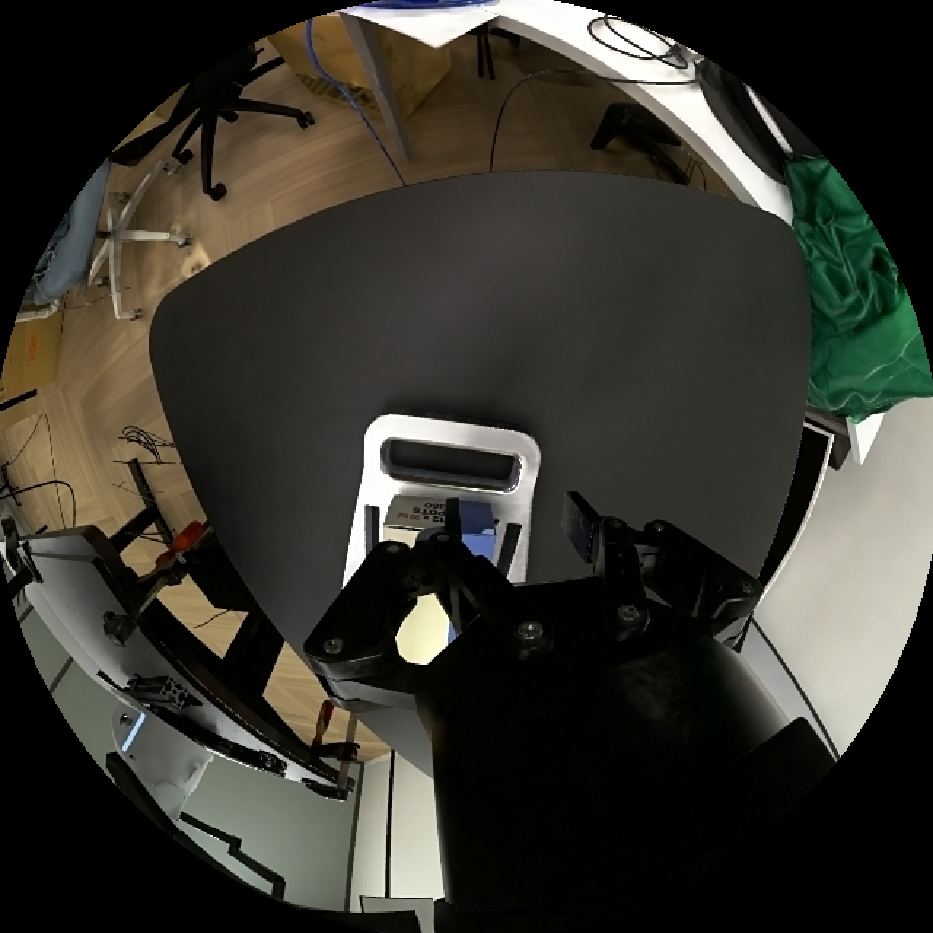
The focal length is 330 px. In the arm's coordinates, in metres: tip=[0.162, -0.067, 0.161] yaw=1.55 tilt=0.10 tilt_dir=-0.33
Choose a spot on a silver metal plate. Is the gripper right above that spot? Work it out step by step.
Silver metal plate: pixel (452, 433)
Going straight down, the gripper lands at: (496, 450)
Offset right in the picture ~ -0.031 m
Offset up in the picture ~ 0.021 m
Picture right, in the arm's axes = (cos(yaw), sin(yaw)) = (cos(1.55), sin(1.55)) = (0.021, 1.000)
Picture up, in the arm's axes = (-sin(yaw), cos(yaw)) = (-1.000, 0.021)
Move = offset right * picture right + offset up * picture up = -0.031 * (0.021, 1.000) + 0.021 * (-1.000, 0.021) = (-0.022, -0.031) m
Target = tip + move = (0.162, -0.067) + (-0.022, -0.031) = (0.140, -0.098) m
Length of the move = sqrt((-0.022)**2 + (-0.031)**2) = 0.038 m
Lined up (within 0.02 m)? 0.038 >= 0.02, so no
